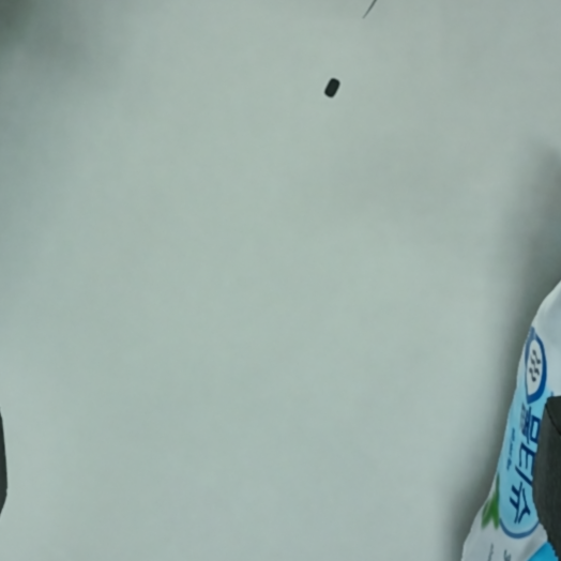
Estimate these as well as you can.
How far must the end effector move forward until its tips are level with the surface at (121, 297), in centimeters? Roughly is fine. Just the number. -> 12
How far left or right of the fingertips is the surface at (121, 297), in centimeters? Roughly is fine. -> 6 to the left
